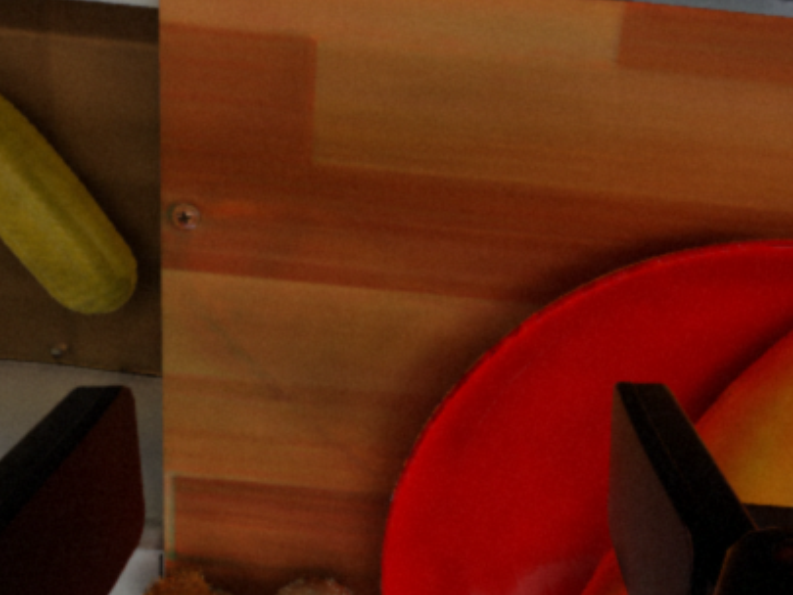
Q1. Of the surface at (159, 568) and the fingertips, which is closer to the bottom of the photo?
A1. The surface at (159, 568) is closer to the bottom edge than the fingertips.

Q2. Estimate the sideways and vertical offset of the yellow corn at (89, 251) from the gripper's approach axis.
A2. The in-plane displacement from the gripper axis to the yellow corn at (89, 251) amounts to 11.1 cm to the left and 1.5 cm down.

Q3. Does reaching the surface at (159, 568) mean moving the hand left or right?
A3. left

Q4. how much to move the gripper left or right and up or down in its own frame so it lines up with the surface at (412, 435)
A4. In the gripper's own frame, pointing the fingers straight at the surface at (412, 435) calls for a shift of 0.1 cm to the left and 4.9 cm down.

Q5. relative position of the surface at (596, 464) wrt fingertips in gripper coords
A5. To get to the surface at (596, 464): 4.8 cm to the right, 5.6 cm down and 9.8 cm forward.

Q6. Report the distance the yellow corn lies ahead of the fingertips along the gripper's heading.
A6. The yellow corn is 16.8 cm ahead.

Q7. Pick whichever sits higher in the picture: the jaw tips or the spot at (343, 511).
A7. The jaw tips are higher in the picture.

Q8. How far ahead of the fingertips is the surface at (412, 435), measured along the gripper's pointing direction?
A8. 10.2 cm from the fingertips.

